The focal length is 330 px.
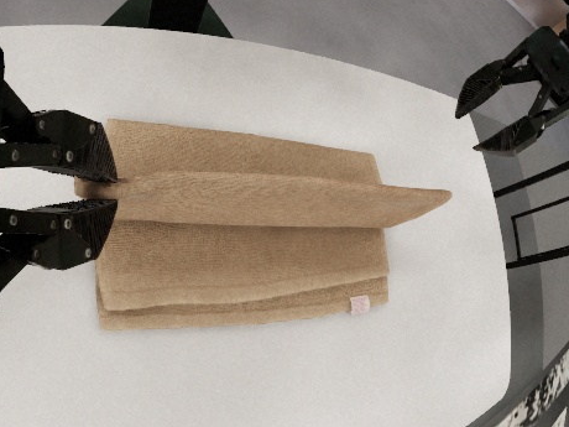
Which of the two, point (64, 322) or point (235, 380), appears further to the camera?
point (235, 380)

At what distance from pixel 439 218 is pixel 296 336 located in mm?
295

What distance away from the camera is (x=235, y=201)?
251mm

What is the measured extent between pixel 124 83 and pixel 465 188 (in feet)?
1.83

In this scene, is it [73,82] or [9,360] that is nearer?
[9,360]

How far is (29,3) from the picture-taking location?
0.96 m

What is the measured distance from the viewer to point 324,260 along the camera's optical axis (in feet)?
1.18

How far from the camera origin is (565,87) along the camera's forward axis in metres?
0.25

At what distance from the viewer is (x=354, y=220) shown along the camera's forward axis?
345 millimetres

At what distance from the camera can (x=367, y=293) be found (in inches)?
14.95

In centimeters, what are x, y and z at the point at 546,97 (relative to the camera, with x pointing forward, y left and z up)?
(28.5, -30.8, 11.9)

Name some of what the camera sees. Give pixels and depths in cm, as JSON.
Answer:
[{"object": "brown towel", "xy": [281, 198], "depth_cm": 26.0}]

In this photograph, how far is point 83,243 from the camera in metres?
0.14

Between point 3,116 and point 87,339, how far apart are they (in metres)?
0.23

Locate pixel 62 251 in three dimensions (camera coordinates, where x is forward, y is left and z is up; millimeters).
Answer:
(115, 91, -18)

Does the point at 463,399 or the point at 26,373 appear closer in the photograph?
the point at 26,373

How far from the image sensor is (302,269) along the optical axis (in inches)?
13.58

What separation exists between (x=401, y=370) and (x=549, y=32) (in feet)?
1.44
